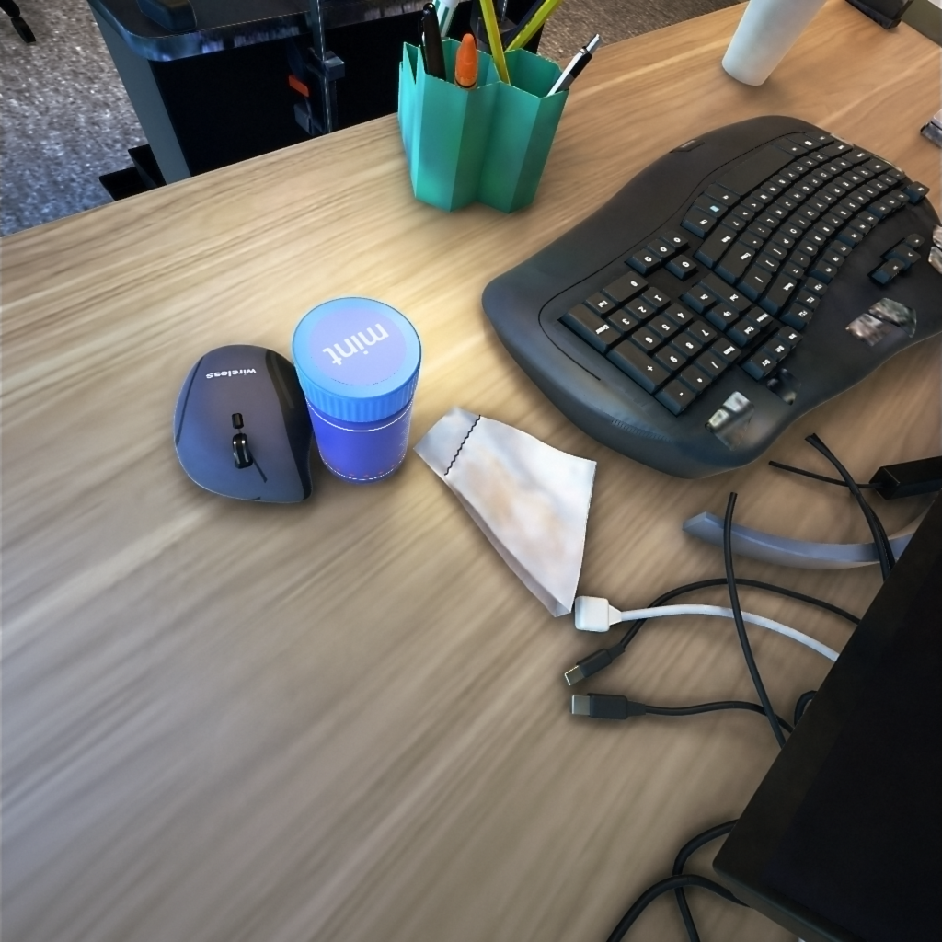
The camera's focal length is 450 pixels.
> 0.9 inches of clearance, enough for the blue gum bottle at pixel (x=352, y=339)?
No.
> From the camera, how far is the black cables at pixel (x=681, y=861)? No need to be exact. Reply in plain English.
The depth of the black cables at pixel (x=681, y=861) is 9 inches.
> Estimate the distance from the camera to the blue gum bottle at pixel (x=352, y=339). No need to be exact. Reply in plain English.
The blue gum bottle at pixel (x=352, y=339) has a depth from the camera of 8 inches.
